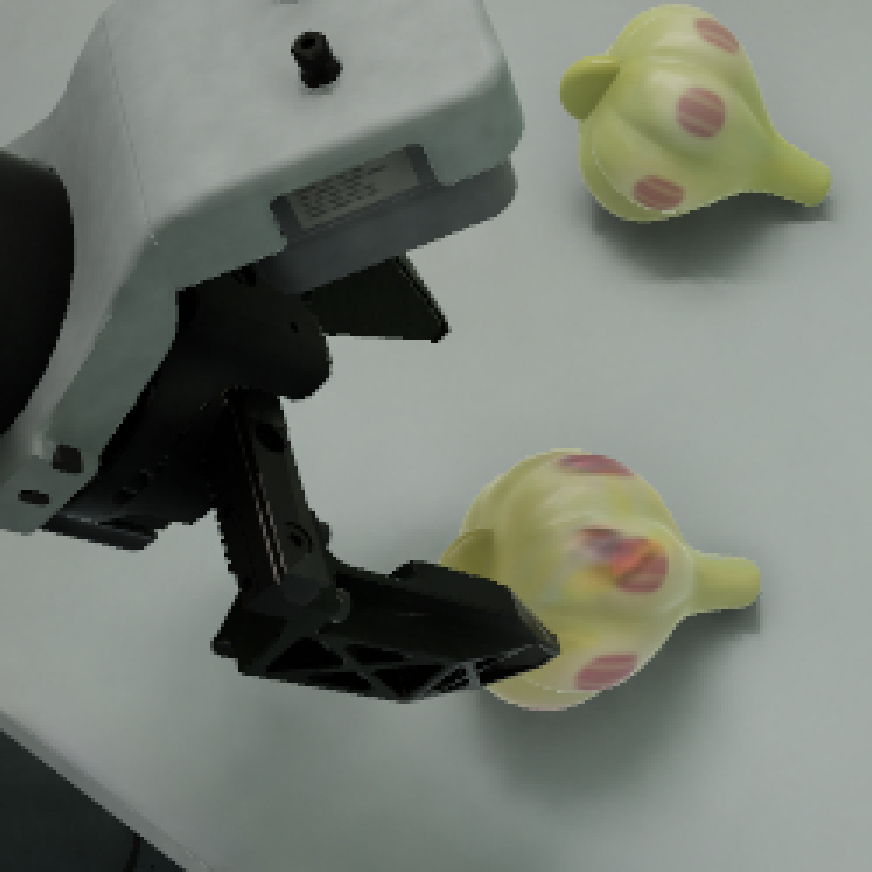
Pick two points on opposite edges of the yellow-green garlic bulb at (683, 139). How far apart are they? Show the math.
True span ≈ 5.5 cm
Edge pixels: (598, 199), (759, 87)
Span in the image = √((759 - 598)² + (199 - 87)²) = 196 px
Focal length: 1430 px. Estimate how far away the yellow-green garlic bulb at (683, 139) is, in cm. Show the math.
Depth = focal length · true span / span in the image = 1430 · 5.5 / 196 = 40.1 cm
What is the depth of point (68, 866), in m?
0.479
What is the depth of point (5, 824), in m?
0.447
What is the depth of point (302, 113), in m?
0.195
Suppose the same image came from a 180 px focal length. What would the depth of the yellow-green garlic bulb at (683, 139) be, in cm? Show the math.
Depth = focal length · true span / span in the image = 180 · 5.5 / 196 = 5.1 cm
